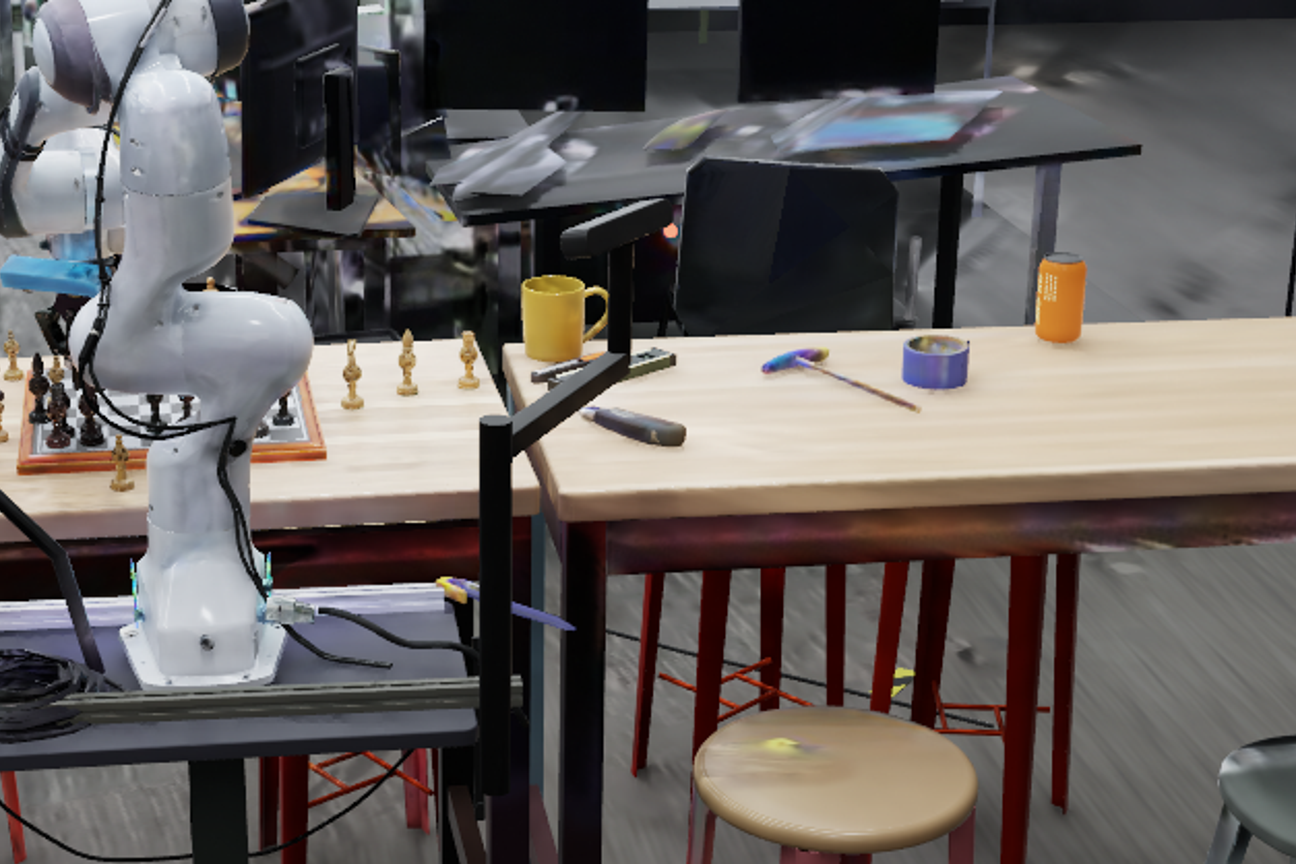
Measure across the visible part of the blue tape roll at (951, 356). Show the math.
Actual span ≈ 9.1 cm
Edges: (901, 362), (969, 362)
Span in the image = 969 - 901 = 68 px
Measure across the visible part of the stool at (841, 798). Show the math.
Actual span ≈ 33.1 cm
Edges: (692, 798), (977, 798)
Span in the image = 977 - 692 = 285 px
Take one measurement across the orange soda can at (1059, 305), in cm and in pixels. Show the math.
Actual span ≈ 12.9 cm
Edges: (1057, 342), (1064, 252)
Span in the image = sqrt((1064 - 1057)^2 + (342 - 252)^2) = 90 px
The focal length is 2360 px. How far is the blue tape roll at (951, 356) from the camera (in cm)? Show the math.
Distance from the camera = focal length * actual span / span in the image = 2360 * 9.1 / 68 = 315.8 cm
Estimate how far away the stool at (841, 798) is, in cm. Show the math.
Distance from the camera = focal length * actual span / span in the image = 2360 * 33.1 / 285 = 274.1 cm
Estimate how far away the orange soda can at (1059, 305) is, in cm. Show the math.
Distance from the camera = focal length * actual span / span in the image = 2360 * 12.9 / 90 = 338.3 cm
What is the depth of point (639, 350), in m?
3.334
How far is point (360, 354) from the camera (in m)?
3.313
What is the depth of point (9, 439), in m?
2.978
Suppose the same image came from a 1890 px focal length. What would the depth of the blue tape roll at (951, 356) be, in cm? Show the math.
Distance from the camera = focal length * actual span / span in the image = 1890 * 9.1 / 68 = 252.9 cm
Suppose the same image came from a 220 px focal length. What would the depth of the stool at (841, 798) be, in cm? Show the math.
Distance from the camera = focal length * actual span / span in the image = 220 * 33.1 / 285 = 25.6 cm
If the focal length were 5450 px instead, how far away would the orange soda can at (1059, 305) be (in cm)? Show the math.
Distance from the camera = focal length * actual span / span in the image = 5450 * 12.9 / 90 = 781.2 cm
